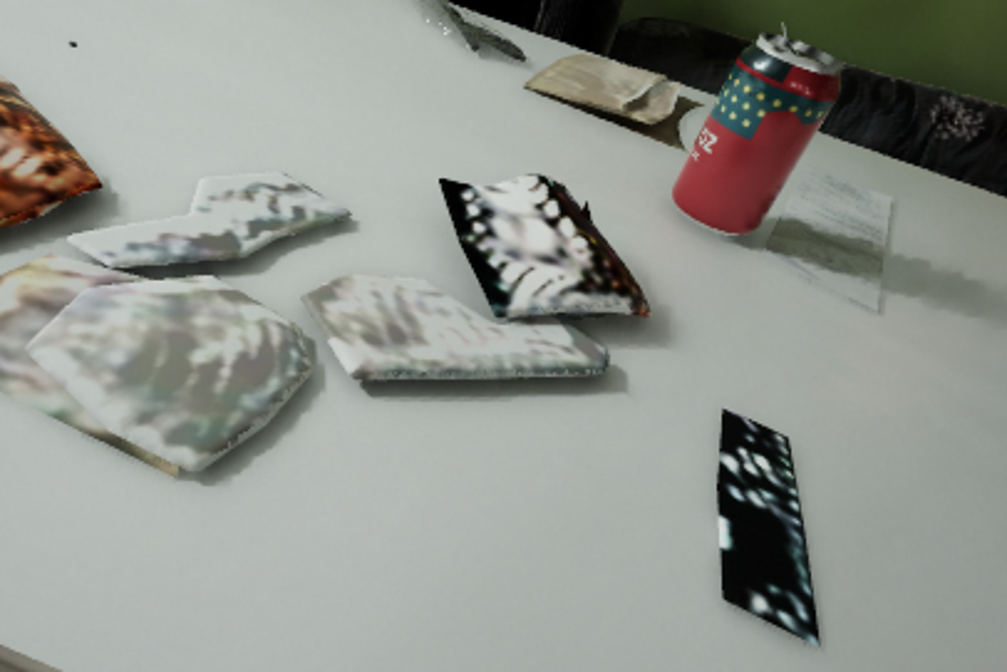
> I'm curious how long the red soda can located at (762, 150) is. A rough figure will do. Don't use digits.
five inches
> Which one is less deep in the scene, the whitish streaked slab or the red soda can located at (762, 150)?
the whitish streaked slab
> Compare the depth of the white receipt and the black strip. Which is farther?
the white receipt
